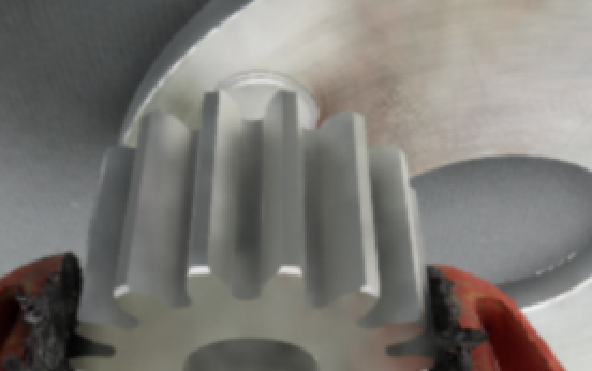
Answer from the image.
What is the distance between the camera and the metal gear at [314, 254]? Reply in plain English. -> The metal gear at [314, 254] sits about 83 mm away.
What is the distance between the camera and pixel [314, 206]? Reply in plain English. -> Pixel [314, 206] sits about 87 mm away.
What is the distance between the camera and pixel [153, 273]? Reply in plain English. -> Pixel [153, 273] sits about 79 mm away.
